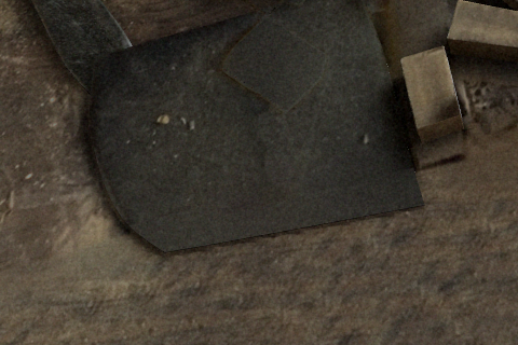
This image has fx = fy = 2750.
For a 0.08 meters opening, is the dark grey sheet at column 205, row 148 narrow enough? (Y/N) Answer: N
